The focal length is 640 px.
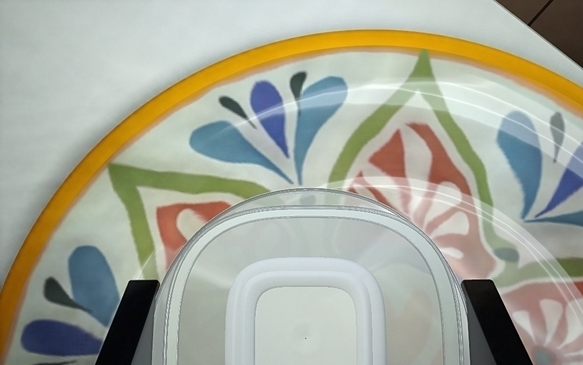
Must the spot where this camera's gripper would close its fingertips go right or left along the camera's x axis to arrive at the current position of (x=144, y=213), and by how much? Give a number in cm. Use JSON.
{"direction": "left", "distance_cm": 5.5}

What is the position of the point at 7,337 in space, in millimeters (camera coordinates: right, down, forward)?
(-91, 50, 205)

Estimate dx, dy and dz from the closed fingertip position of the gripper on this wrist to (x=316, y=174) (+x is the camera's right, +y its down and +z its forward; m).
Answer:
(0.005, -0.030, 0.066)

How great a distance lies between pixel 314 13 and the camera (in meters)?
0.253

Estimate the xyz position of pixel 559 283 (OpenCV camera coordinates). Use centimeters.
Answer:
(9.4, 3.5, 22.3)

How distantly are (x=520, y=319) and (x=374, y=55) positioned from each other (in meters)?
0.106

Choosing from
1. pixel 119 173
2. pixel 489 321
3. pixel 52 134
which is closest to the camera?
pixel 489 321

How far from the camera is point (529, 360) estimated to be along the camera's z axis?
12.7 centimetres

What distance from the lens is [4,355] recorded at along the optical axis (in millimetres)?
203

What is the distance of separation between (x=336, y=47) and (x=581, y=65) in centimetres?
115.5

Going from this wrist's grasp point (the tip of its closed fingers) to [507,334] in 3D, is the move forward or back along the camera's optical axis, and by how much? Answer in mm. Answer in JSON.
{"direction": "back", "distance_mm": 31}

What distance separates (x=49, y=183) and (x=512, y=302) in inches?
6.73

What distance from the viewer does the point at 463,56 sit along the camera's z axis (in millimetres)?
231

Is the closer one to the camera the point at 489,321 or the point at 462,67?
the point at 489,321

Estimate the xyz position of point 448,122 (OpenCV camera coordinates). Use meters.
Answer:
(0.056, -0.021, 0.229)

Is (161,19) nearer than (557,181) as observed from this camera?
No

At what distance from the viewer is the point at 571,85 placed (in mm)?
229

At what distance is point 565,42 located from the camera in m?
1.247

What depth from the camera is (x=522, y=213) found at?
0.746ft

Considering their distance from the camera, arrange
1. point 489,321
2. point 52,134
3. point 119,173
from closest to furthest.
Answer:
1. point 489,321
2. point 119,173
3. point 52,134

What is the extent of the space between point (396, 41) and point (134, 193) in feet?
0.354

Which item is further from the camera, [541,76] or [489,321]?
[541,76]

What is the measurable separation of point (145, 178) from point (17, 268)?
1.98 inches

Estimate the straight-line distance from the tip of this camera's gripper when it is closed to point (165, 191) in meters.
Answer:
0.078

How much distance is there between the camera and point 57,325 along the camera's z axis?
0.207 m

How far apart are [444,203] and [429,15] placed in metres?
0.078

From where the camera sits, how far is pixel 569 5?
126.7cm
